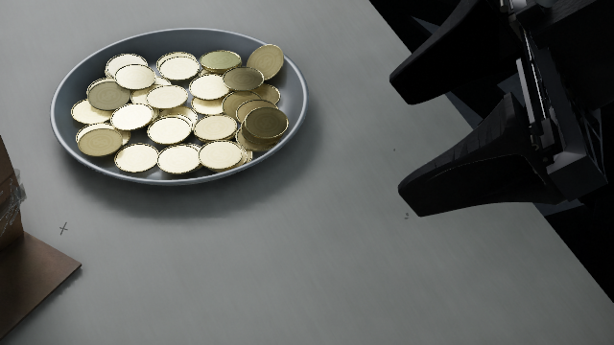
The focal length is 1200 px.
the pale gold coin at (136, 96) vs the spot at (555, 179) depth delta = 446mm
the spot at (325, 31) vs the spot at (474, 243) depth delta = 204mm
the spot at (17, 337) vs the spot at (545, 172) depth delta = 245mm
